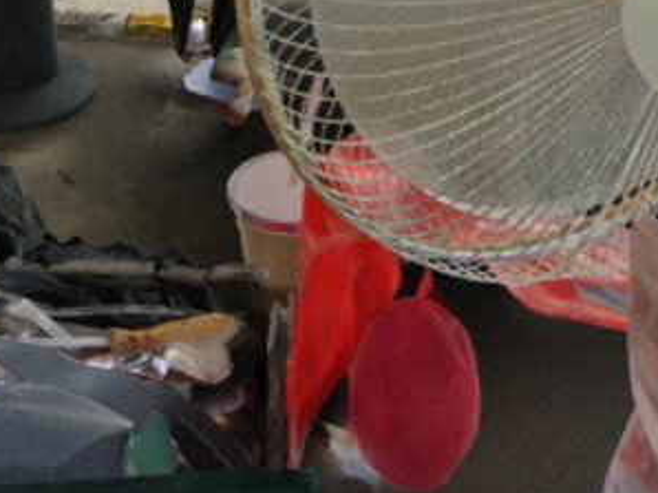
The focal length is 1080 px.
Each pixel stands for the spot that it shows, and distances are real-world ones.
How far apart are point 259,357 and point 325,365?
14.3cm

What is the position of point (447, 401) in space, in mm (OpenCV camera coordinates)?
(70, 92, 651)

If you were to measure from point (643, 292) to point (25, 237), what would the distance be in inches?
19.27

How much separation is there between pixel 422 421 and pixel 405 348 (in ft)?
0.148

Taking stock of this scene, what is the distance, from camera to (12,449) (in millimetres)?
427

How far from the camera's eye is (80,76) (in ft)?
3.526

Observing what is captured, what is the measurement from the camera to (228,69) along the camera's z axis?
1079 mm

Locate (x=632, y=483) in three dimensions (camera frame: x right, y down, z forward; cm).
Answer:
(15.8, 12.3, 57.0)

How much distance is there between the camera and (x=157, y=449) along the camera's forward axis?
469 millimetres

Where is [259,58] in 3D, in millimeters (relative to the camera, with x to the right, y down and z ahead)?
(-29, -78, 449)

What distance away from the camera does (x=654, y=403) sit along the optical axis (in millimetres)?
502

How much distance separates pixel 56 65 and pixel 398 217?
23.42 inches

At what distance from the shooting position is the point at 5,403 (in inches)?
19.07

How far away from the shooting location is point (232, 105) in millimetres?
1041

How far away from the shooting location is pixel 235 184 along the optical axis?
0.736m

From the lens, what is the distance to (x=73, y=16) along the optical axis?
120.4cm

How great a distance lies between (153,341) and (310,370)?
147 millimetres
